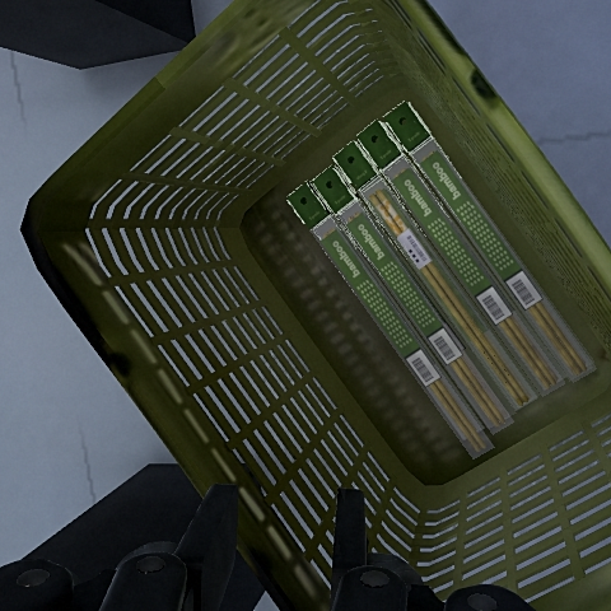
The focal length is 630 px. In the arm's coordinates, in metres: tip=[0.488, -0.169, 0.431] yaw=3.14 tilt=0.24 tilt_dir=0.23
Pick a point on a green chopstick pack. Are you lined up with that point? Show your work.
Green chopstick pack: at (404, 349)
Spot straight below the gripper: (449, 283)
Error right in the picture ≈ -0.035 m
Error up in the picture ≈ -0.066 m
Picture right, in the arm's axes = (cos(yaw), sin(yaw)) = (cos(3.14), sin(3.14)) = (-1.000, 0.002)
Picture up, in the arm's axes = (-sin(yaw), cos(yaw)) = (-0.002, -1.000)
Move = error right × picture right + error up × picture up = -0.035 × (-1.000, 0.002) + (-0.066) × (-0.002, -1.000) = (0.035, 0.066) m
Target = tip + move = (0.488, -0.169) + (0.035, 0.066) = (0.523, -0.103) m
Length of the move = √(0.035² + 0.066²) = 0.075 m
Lined up (within 0.02 m)? 0.075 ≥ 0.02, so no
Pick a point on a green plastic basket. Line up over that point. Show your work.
Green plastic basket: at (523, 196)
Spot straight below the gripper: (449, 283)
Error right in the picture ≈ 0.054 m
Error up in the picture ≈ 0.082 m
Picture right, in the arm's axes = (cos(yaw), sin(yaw)) = (cos(3.14), sin(3.14)) = (-1.000, 0.002)
Picture up, in the arm's axes = (-sin(yaw), cos(yaw)) = (-0.002, -1.000)
Move = error right × picture right + error up × picture up = 0.054 × (-1.000, 0.002) + 0.082 × (-0.002, -1.000) = (-0.054, -0.082) m
Target = tip + move = (0.488, -0.169) + (-0.054, -0.082) = (0.434, -0.251) m
Length of the move = √((-0.054)² + (-0.082)²) = 0.098 m
Lined up already (within 0.02 m)? 0.098 ≥ 0.02, so no
